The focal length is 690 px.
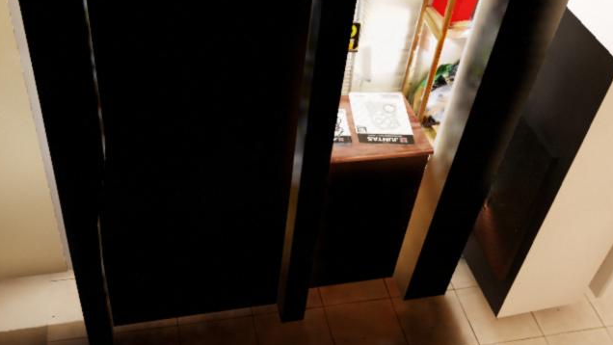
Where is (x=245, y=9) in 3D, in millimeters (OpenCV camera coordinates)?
(-185, -494, 2104)

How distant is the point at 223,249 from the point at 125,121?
79.0cm

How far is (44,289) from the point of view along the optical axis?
125.23 inches

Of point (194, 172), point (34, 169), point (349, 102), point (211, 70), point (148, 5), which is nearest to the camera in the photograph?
point (148, 5)

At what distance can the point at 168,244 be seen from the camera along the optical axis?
2771 mm

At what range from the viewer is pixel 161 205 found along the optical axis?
261.0 centimetres

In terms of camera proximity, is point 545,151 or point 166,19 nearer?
point 166,19

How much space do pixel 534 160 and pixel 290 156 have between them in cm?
98.0

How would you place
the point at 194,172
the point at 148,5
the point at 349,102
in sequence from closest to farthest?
the point at 148,5 → the point at 194,172 → the point at 349,102

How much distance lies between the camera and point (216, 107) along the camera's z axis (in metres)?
2.343

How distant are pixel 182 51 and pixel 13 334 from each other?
63.69 inches

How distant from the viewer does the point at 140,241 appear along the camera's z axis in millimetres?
2721

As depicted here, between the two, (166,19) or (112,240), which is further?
(112,240)

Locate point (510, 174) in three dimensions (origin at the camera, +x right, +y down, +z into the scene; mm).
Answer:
(870, 10, 2923)

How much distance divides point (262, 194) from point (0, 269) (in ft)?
4.381

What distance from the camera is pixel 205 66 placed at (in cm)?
221.8

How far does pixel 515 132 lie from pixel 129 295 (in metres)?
1.758

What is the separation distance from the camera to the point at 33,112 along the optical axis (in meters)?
2.616

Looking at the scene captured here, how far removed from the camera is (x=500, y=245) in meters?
3.060

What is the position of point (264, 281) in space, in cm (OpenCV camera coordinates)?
(-18.8, 49.0, 309.8)

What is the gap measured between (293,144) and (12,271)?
153.7cm

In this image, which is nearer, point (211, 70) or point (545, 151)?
point (211, 70)

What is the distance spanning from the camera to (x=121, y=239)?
2690mm
